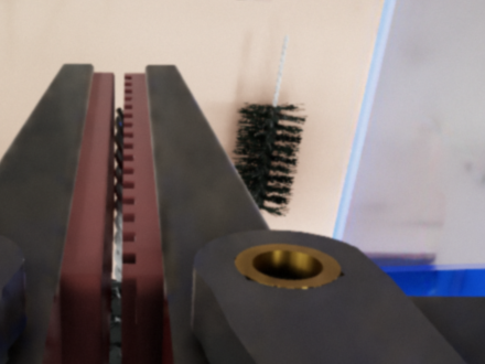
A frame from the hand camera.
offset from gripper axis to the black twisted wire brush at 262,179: 2 in to the right / 3 in down.
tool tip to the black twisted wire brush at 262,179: 8 in.
